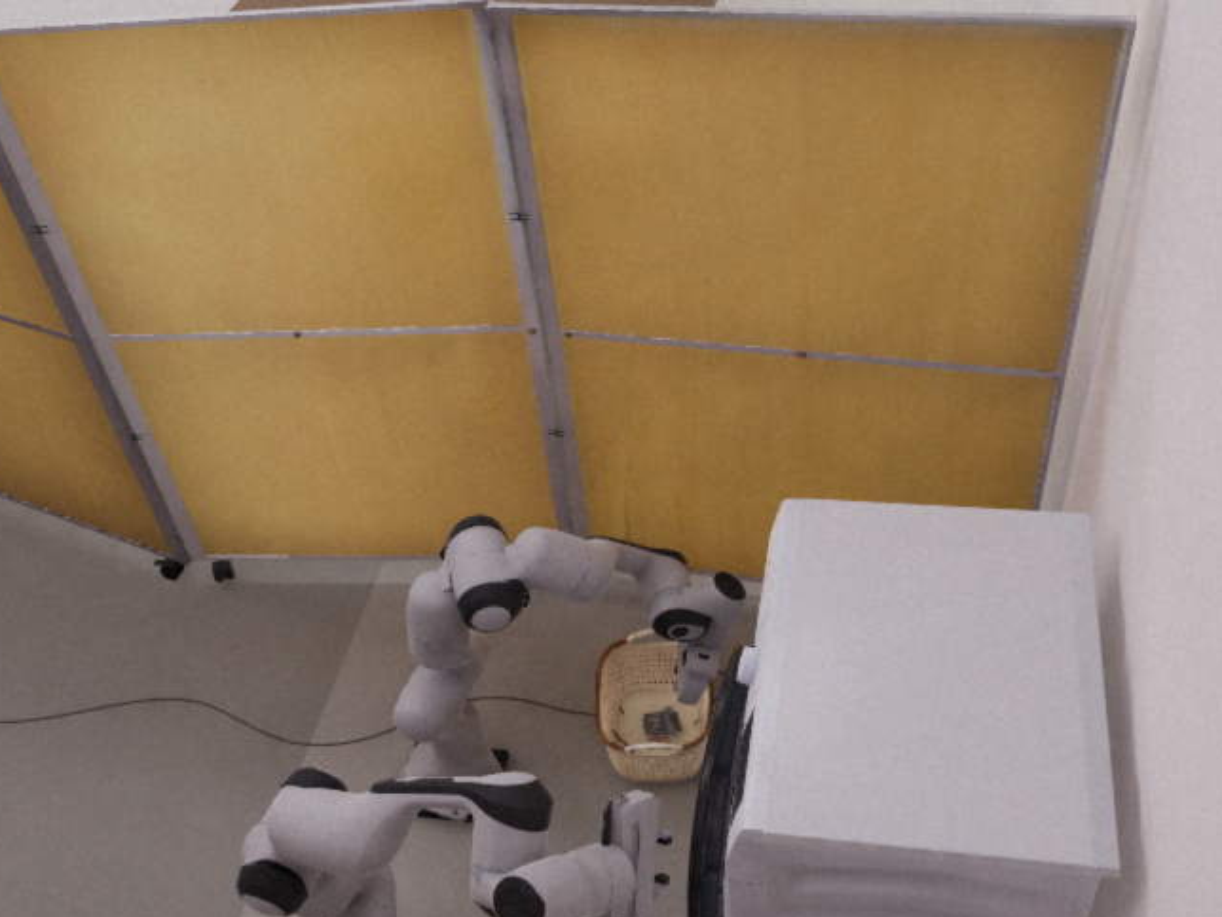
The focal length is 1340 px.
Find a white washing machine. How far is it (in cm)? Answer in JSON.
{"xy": [970, 881], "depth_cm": 167.4}
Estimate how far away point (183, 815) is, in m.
2.824
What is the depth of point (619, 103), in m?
2.209
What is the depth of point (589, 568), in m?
2.305
